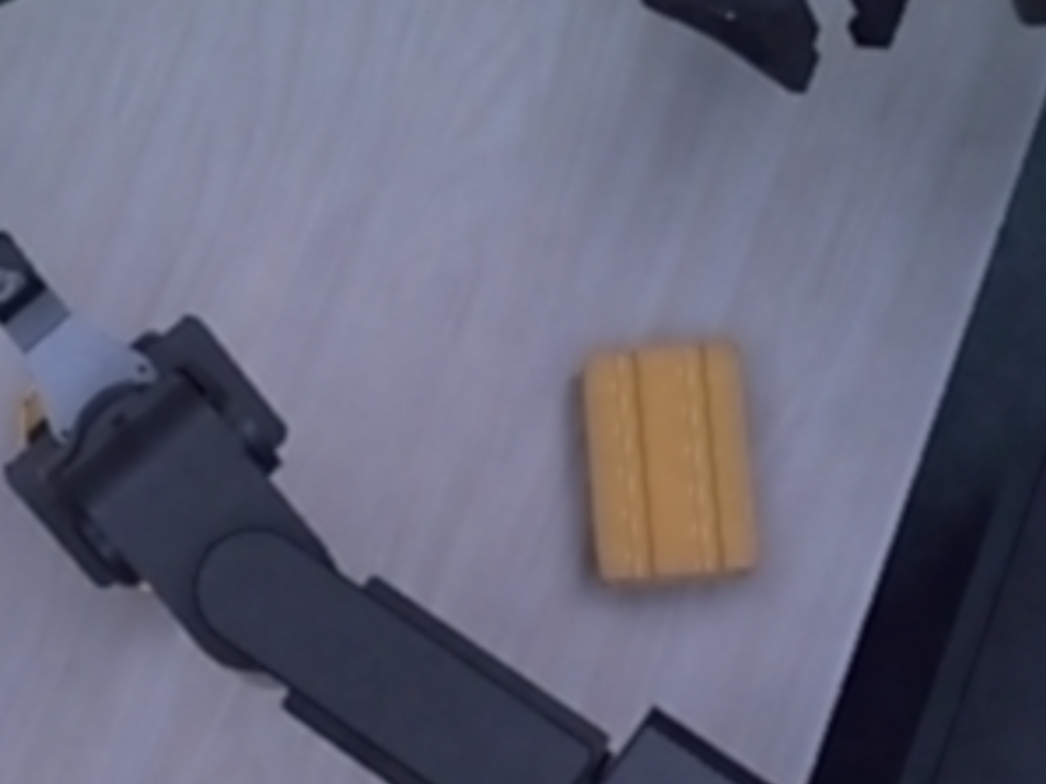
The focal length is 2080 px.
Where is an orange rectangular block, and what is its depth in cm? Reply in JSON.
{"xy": [673, 477], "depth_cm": 93.4}
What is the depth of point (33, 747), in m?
0.995
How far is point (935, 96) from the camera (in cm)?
96.9
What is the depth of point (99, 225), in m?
1.030
